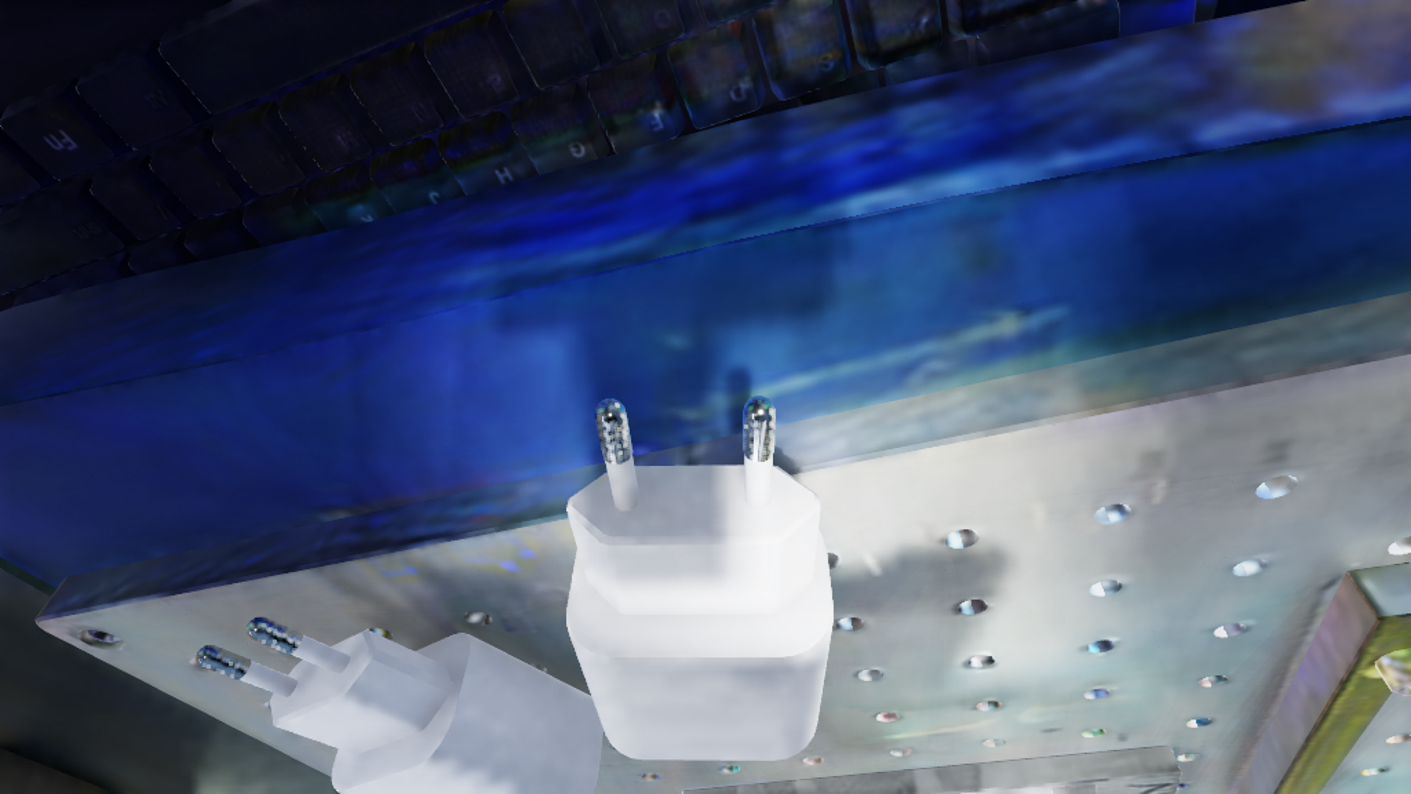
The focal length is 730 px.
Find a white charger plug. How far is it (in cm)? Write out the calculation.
Location: (744, 633)
Endpoints: (572, 578), (829, 578)
Size in the image = 829 - 572 = 257 px
Real size ≈ 4.0 cm
Depth = focal length * real size / size in the image = 730 * 4.0 / 257 = 11.4 cm
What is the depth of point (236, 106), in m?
0.16
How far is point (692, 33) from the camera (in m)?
0.15
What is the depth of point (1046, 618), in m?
0.15
